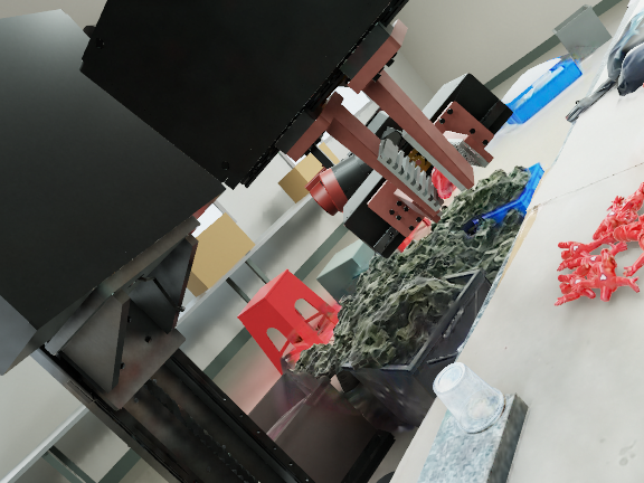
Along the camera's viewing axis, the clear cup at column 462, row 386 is 0.307 m out.
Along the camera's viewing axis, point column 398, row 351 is 1.464 m out.
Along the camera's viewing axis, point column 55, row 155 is 0.506 m out.
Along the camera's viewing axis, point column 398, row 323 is 1.538 m out.
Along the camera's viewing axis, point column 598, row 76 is 0.849 m out.
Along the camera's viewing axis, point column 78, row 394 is 0.646 m out.
